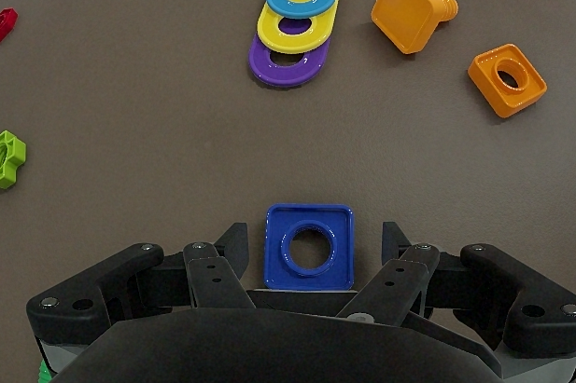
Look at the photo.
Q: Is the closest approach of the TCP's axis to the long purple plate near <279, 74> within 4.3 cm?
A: No
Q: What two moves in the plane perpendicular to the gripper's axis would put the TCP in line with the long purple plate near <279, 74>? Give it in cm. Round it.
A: Left by 2 cm, up by 9 cm
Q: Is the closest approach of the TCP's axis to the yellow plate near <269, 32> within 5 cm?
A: No
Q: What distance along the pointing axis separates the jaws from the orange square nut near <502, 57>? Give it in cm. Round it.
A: 5 cm
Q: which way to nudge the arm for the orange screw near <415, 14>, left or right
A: Right
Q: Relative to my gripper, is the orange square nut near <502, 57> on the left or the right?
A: Right
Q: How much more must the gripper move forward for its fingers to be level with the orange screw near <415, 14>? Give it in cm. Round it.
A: 4 cm
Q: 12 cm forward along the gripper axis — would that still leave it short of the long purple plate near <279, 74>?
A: No
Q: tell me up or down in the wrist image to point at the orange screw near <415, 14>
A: Up
